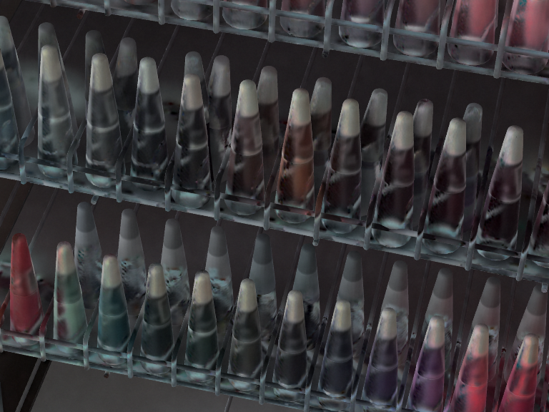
(1) How far back from the lens is pixel column 36, row 366 in cm?
Solution: 129.7 centimetres
(2) camera to pixel column 185, row 24 distance pls
(in cm)
Solution: 85.1 centimetres
(3) Give me the depth of pixel column 332, row 277. (in cm)
Solution: 113.3 centimetres
